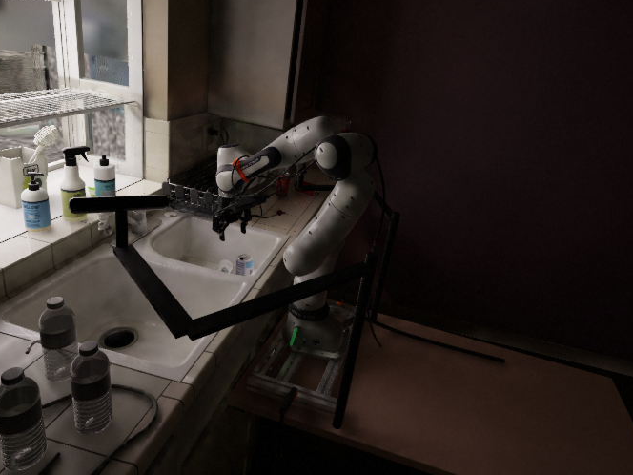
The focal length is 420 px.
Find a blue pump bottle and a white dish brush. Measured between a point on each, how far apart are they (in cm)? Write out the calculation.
Blue pump bottle: at (33, 221), depth: about 125.1 cm
White dish brush: at (51, 134), depth: about 138.8 cm
Offset in the image plane: about 28.7 cm
Depth offset = 138.8 - 125.1 = 13.7 cm
Total distance = sqrt(offset in the image plane^2 + depth offset^2) = sqrt(28.7^2 + 13.7^2) = 31.8 cm
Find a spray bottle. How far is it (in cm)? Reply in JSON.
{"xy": [74, 184], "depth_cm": 131.9}
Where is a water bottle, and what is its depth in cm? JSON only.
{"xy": [60, 361], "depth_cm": 88.5}
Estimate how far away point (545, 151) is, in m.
2.362
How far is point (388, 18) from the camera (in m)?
2.273
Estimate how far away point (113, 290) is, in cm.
142.2
